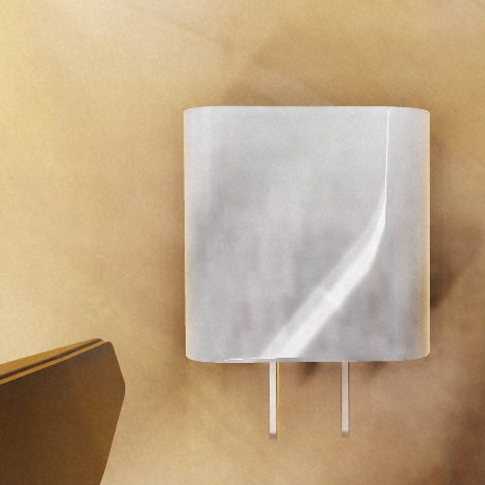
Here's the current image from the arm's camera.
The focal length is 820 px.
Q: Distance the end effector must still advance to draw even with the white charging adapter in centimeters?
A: 2.2 centimetres
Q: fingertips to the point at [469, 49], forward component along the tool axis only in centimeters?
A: 6.7 centimetres
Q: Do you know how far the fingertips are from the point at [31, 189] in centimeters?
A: 7.8 centimetres
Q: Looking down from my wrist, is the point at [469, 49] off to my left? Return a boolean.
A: False
